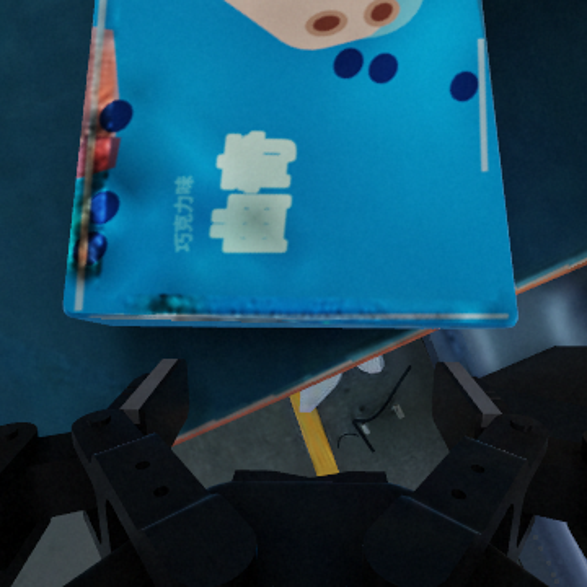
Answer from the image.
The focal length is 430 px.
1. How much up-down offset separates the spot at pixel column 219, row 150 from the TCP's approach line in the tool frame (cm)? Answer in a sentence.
Relative to where the jaws point in the wrist view, the spot at pixel column 219, row 150 is 7.9 cm up.
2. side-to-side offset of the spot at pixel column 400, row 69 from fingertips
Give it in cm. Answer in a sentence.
Relative to the jaws, the side-to-side position of the spot at pixel column 400, row 69 is 3.2 cm right.
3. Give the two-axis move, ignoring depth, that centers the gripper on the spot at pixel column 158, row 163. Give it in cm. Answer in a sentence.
The lateral and vertical move bringing the gripper in line with the spot at pixel column 158, row 163 is 5.1 cm left and 7.4 cm up.
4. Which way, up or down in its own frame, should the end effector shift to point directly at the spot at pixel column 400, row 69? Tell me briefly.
Move up.
